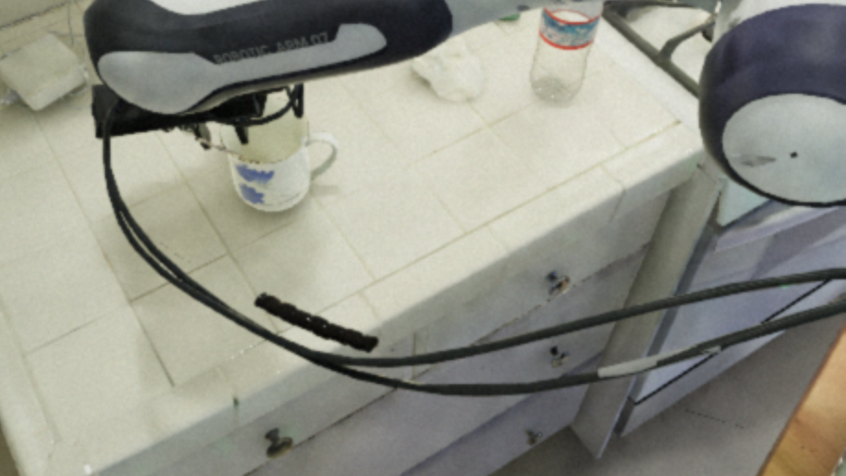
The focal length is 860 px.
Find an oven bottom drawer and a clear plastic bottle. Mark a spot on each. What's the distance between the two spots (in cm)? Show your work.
Oven bottom drawer: at (692, 379), depth ≈ 155.6 cm
Clear plastic bottle: at (560, 81), depth ≈ 98.5 cm
Difference in the image plane ≈ 57.7 cm
Depth difference = 155.6 - 98.5 = 57.1 cm
Straight-line distance = √(difference in the image plane² + depth difference²) = √(57.7² + 57.1²) = 81.2 cm
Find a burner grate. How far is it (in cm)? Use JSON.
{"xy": [653, 54], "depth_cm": 106.8}
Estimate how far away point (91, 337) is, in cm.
84.9
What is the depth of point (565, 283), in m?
1.020
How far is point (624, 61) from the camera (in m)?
1.070
